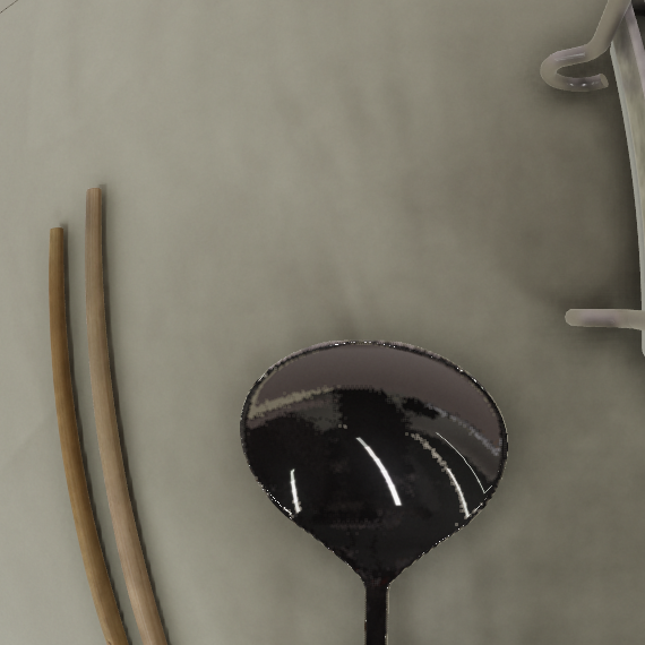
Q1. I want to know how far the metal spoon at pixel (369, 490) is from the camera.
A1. Around 87 mm.

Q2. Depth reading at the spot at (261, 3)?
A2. Around 117 mm.

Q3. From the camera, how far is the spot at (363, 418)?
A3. Around 82 mm.

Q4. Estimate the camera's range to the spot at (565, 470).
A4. Around 97 mm.

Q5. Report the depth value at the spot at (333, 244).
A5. Around 113 mm.

